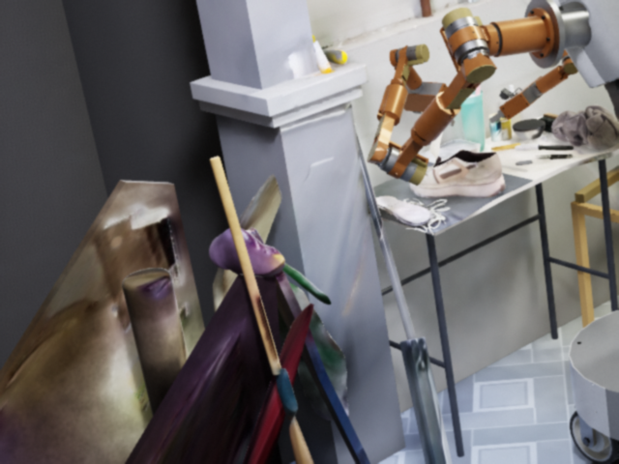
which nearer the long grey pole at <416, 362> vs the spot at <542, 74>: the long grey pole at <416, 362>
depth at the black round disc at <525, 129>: 13.2 ft
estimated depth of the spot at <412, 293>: 13.3 ft
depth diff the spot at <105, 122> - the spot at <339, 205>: 3.0 ft
